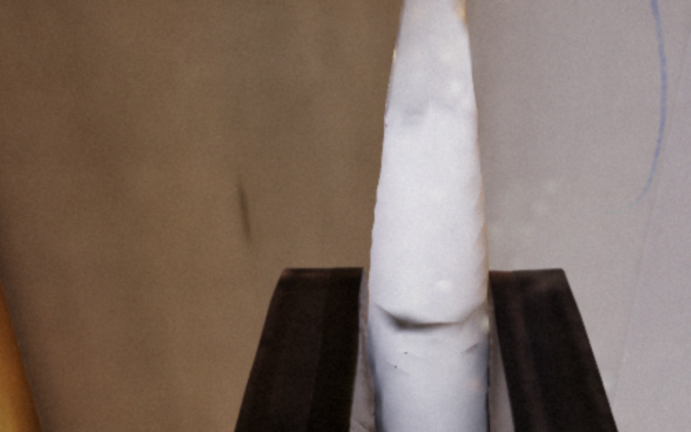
> please estimate depth for pixel <176, 47>
(Unit: cm)
The camera is 18.8 centimeters from pixel <176, 47>.
> How much distance separates the camera from pixel <25, 41> (cm)?
I'd estimate 19.0 centimeters.
> Is the distance from the camera to pixel <537, 186> greater than the distance to pixel <464, 314>? Yes or no?
Yes
> Estimate the distance that separates pixel <653, 19> and pixel <25, 41>. (Unit: cm)
My estimate is 12.6 centimeters.
> Estimate the camera's range to pixel <194, 275>. (Unit: cm)
Looks like 21.2 centimeters.
> What's the depth of pixel <653, 19> in this frame (cm)?
Roughly 17.3 centimeters from the viewpoint.
> Checking: how far is pixel <14, 18> from my camera right now (cm)?
I'd say 18.8 centimeters.
